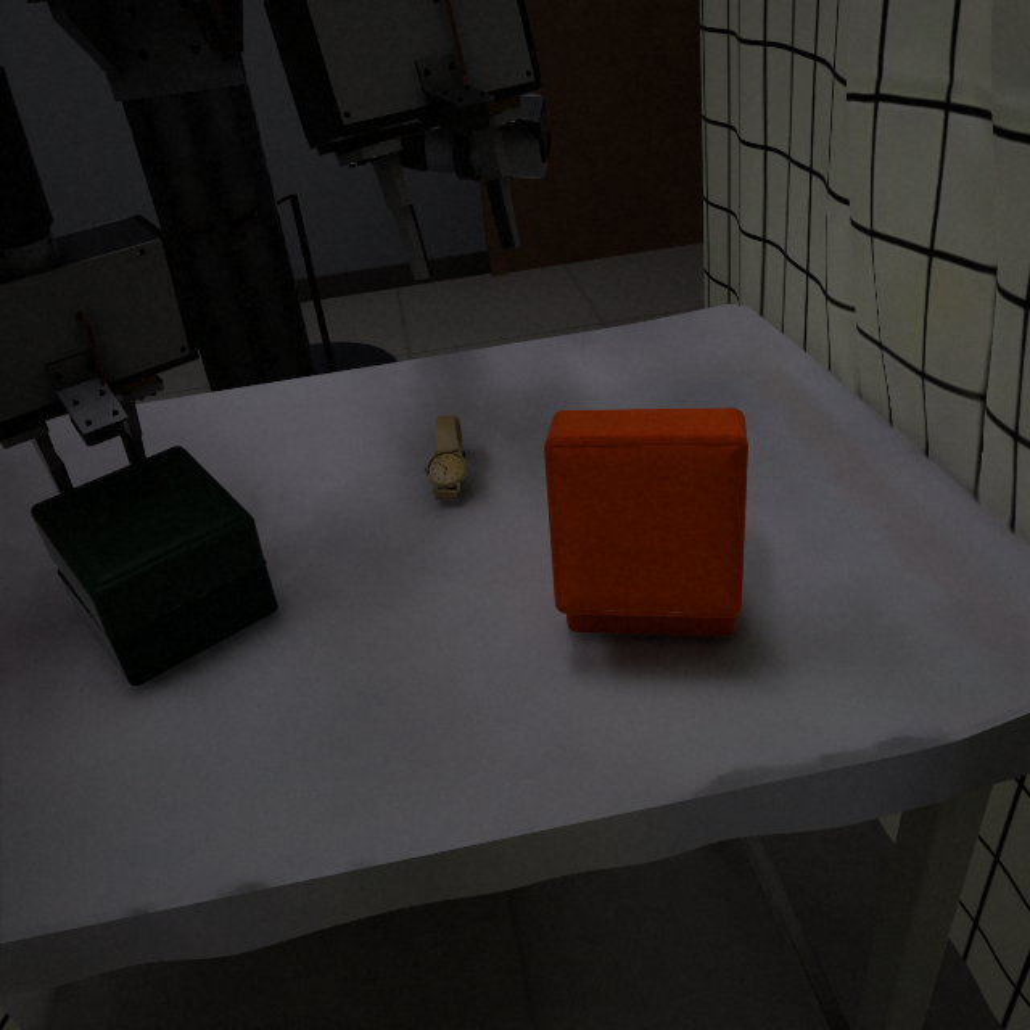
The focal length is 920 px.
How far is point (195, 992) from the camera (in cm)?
117.8
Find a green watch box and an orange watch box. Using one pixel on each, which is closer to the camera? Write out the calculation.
Green watch box: pixel (182, 591), depth ≈ 55.7 cm
Orange watch box: pixel (668, 564), depth ≈ 48.4 cm
Compare the depths: 48.4 < 55.7
Closer to the camera: orange watch box
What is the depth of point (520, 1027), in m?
1.101
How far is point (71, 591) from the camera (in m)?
0.589
